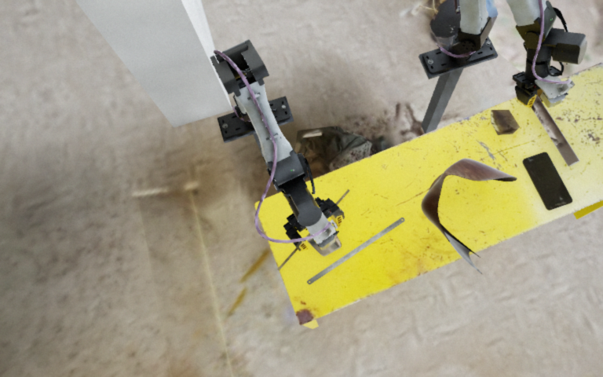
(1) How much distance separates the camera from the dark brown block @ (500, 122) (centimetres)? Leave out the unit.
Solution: 129
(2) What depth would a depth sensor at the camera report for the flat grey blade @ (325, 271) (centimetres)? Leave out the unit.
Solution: 124
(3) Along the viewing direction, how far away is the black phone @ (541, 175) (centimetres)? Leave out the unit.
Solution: 126
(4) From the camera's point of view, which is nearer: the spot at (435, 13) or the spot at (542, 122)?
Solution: spot at (542, 122)
